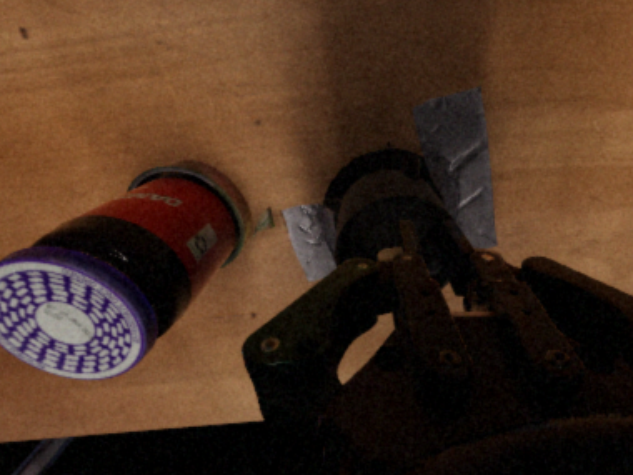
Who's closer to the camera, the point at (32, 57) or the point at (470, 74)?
The point at (470, 74)
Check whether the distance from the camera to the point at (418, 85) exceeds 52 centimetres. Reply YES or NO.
NO
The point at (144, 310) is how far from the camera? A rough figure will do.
15 centimetres
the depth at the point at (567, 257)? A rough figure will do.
24 centimetres
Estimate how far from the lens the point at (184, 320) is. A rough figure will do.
32 centimetres
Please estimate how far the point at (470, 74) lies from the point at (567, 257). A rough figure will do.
18 centimetres
